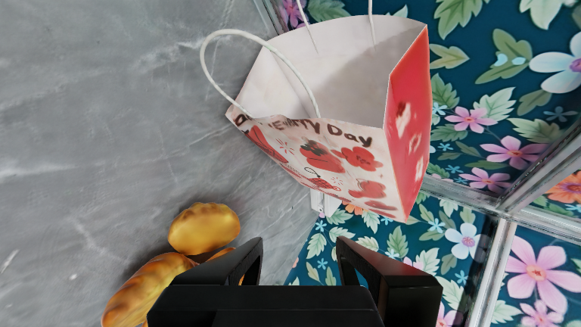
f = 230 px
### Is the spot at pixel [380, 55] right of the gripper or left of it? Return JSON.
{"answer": "right"}

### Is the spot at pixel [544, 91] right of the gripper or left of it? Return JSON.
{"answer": "right"}

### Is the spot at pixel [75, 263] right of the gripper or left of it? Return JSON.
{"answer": "left"}

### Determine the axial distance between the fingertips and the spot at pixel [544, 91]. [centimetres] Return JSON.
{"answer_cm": 17.4}

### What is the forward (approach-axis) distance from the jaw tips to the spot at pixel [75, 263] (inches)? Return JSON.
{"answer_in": 2.1}

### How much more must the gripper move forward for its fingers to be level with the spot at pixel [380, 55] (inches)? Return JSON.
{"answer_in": 6.4}

